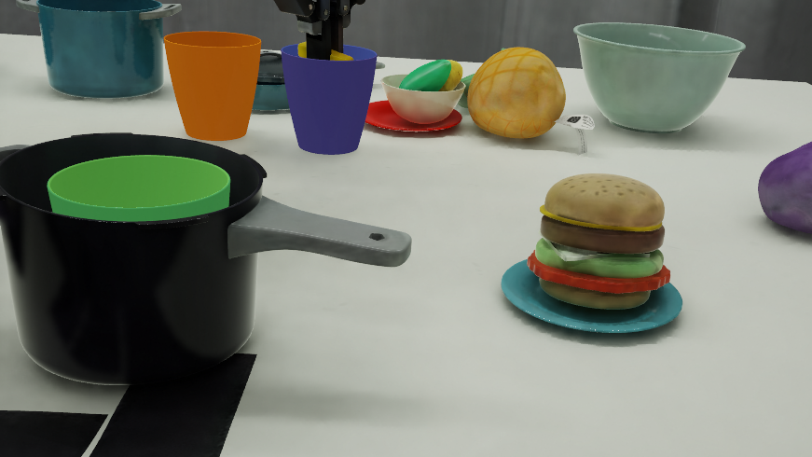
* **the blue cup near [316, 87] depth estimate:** 0.729 metres
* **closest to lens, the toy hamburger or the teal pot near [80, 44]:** The toy hamburger
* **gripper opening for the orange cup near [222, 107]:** 0.067 metres
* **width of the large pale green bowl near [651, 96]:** 0.135 metres
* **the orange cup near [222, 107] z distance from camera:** 0.760 metres
